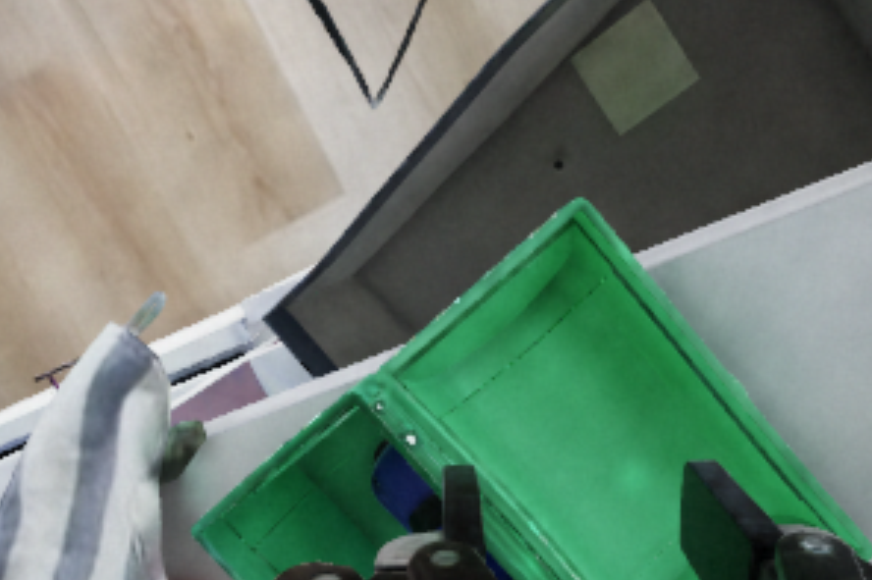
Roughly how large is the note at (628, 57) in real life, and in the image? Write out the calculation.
Physical size ≈ 4.8 cm
Opposite edges: (609, 29), (660, 105)
Size in the image = √((660 − 609)² + (105 − 29)²) = 92 px
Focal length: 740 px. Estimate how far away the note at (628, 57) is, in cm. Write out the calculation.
Depth = focal length × physical size ÷ size in the image = 740 × 4.8 ÷ 92 = 38.6 cm
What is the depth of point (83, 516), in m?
0.300
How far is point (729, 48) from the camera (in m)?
0.383
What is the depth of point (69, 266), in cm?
100.1
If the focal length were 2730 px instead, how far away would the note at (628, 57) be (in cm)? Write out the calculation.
Depth = focal length × physical size ÷ size in the image = 2730 × 4.8 ÷ 92 = 142.4 cm
